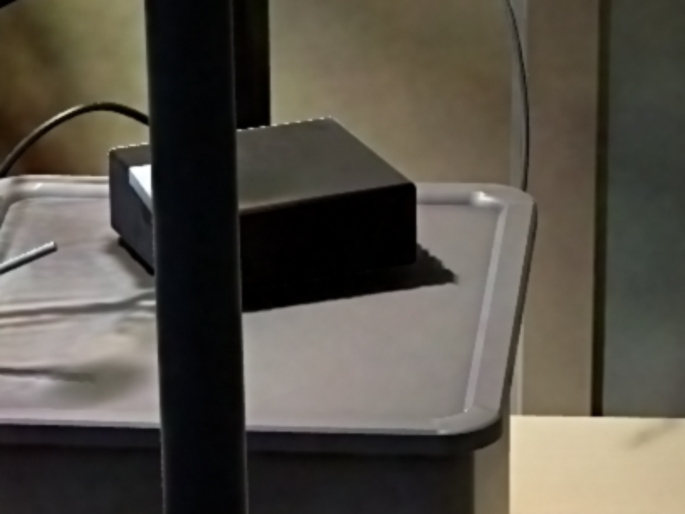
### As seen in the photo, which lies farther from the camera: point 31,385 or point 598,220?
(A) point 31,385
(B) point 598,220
B

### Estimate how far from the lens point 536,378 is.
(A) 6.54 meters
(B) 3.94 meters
B

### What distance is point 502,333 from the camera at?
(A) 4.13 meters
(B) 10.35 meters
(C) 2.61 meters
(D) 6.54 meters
C

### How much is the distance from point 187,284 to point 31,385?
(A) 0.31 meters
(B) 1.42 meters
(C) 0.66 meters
A

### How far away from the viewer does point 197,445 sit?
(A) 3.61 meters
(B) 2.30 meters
B

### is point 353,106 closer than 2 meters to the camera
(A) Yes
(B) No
B

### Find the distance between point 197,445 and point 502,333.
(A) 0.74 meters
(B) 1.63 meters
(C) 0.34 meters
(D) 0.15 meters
C

